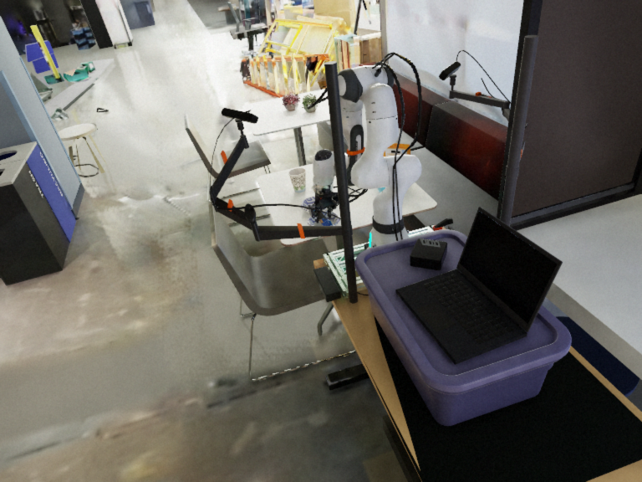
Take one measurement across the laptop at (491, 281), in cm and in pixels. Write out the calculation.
Physical span ≈ 34.7 cm
Opposite edges: (434, 339), (532, 241)
Span in pixels = √((532 − 434)² + (339 − 241)²) = 139 px
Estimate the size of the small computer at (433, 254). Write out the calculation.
Physical span ≈ 10.4 cm
Opposite edges: (412, 251), (445, 256)
Span in pixels = √((445 − 412)² + (256 − 251)²) = 33 px
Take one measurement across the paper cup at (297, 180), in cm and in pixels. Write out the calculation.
Physical span ≈ 13.4 cm
Opposite edges: (297, 168), (297, 193)
Span in pixels = 193 − 168 = 25 px
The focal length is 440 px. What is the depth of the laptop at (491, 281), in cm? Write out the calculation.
Distance from the camera = focal length × physical span ÷ span in pixels = 440 × 34.7 ÷ 139 = 109.8 cm
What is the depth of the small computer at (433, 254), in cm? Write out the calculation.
Distance from the camera = focal length × physical span ÷ span in pixels = 440 × 10.4 ÷ 33 = 138.7 cm
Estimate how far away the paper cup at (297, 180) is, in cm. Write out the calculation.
Distance from the camera = focal length × physical span ÷ span in pixels = 440 × 13.4 ÷ 25 = 235.8 cm
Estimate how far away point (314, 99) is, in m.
3.326
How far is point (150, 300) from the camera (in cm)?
294.0
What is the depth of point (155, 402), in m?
2.262
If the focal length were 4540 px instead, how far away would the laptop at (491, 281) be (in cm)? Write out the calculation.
Distance from the camera = focal length × physical span ÷ span in pixels = 4540 × 34.7 ÷ 139 = 1133.4 cm
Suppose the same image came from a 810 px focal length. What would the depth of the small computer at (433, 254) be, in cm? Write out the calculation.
Distance from the camera = focal length × physical span ÷ span in pixels = 810 × 10.4 ÷ 33 = 255.3 cm
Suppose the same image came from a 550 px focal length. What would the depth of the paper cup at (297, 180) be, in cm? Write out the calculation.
Distance from the camera = focal length × physical span ÷ span in pixels = 550 × 13.4 ÷ 25 = 294.8 cm
